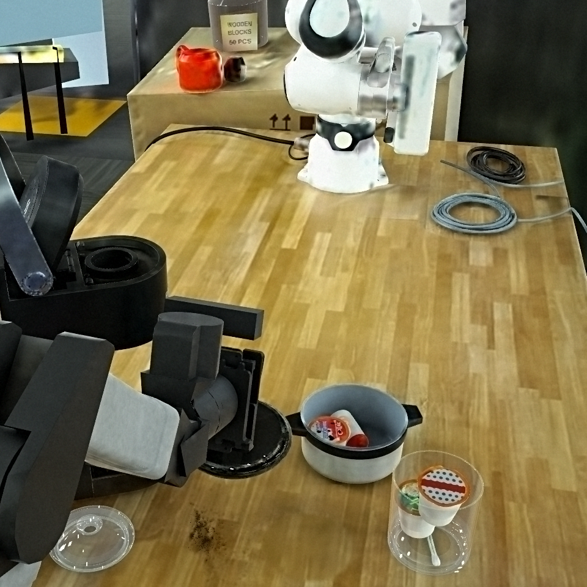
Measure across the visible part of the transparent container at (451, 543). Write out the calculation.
True size ~ 12.5 cm
Edge pixels: (430, 574), (440, 451)
Apparent size = sqrt((440 - 430)**2 + (574 - 451)**2) = 123 px
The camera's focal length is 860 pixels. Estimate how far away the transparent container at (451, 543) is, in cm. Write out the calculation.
Distance from the camera = focal length * true size / apparent size = 860 * 12.5 / 123 = 87.4 cm
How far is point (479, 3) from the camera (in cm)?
241.8
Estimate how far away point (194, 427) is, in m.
0.689
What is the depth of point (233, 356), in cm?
82.4
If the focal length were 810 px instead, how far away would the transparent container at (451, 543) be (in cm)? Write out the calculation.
Distance from the camera = focal length * true size / apparent size = 810 * 12.5 / 123 = 82.3 cm
